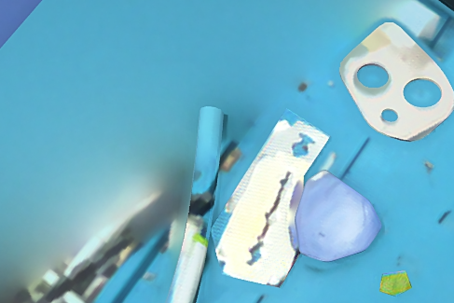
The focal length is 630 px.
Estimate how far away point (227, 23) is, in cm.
22.1
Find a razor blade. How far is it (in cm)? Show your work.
Pixel: (267, 193)
Opposite edges: (233, 277), (321, 130)
Span in the image = sqrt((321 - 233)^2 + (277 - 130)^2) = 171 px
True span: about 5.7 cm
Depth = focal length * true span / span in the image = 630 * 5.7 / 171 = 21.0 cm
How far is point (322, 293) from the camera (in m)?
0.198
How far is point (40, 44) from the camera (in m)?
0.218
